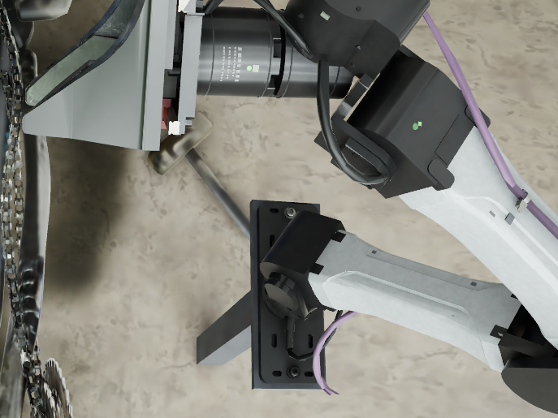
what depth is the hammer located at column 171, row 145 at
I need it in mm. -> 1438
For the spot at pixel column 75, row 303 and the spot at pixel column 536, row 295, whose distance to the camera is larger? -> spot at pixel column 75, row 303
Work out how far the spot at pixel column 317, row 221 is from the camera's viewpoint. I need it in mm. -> 848
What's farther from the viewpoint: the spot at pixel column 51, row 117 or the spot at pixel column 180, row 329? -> spot at pixel column 180, row 329
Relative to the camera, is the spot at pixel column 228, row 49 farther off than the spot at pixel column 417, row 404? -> Nope.
